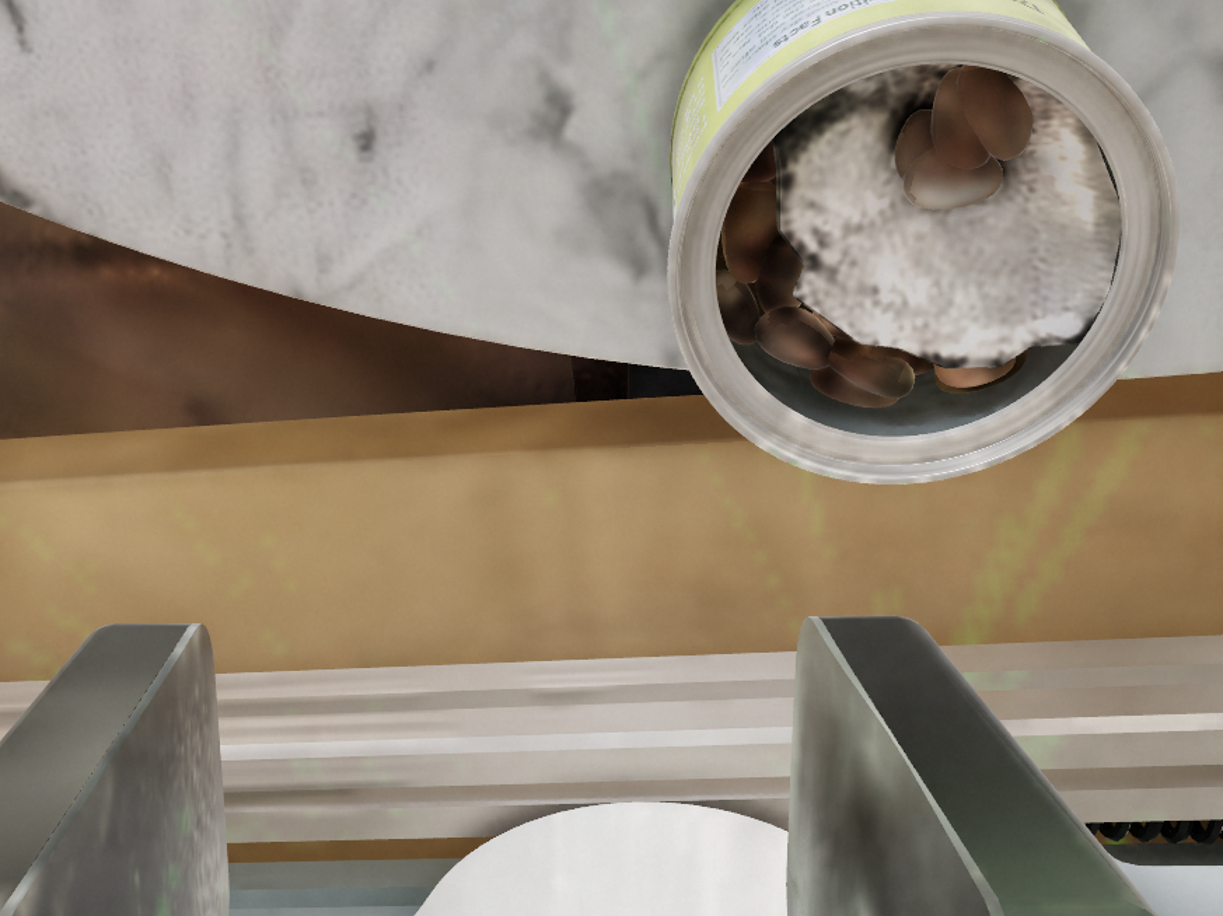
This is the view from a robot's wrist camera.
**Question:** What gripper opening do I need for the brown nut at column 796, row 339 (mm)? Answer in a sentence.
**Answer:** The brown nut at column 796, row 339 is roughly 16 mm across.

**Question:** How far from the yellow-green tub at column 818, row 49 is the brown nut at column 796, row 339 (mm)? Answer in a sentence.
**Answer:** Between the brown nut at column 796, row 339 and the yellow-green tub at column 818, row 49, the distance is 62 mm.

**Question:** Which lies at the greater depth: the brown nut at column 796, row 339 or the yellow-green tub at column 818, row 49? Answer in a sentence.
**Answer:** Between the yellow-green tub at column 818, row 49 and the brown nut at column 796, row 339, the one that lies farther from the camera is the brown nut.

